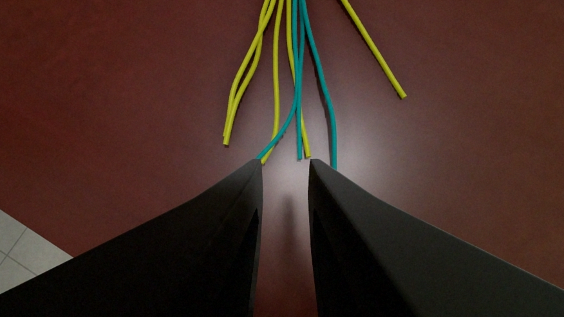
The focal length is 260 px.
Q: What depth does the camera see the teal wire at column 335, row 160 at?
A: 12.2 centimetres
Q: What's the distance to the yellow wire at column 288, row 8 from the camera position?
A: 13.8 centimetres
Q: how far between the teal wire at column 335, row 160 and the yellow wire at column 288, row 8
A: 8.6 centimetres
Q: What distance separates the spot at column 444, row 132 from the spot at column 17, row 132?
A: 21.6 centimetres
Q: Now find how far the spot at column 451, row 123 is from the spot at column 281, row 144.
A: 8.7 centimetres
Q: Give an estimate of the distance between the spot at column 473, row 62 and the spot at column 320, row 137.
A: 9.2 centimetres
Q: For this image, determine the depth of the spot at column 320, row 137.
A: 12.9 centimetres
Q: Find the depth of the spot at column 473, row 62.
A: 13.5 centimetres
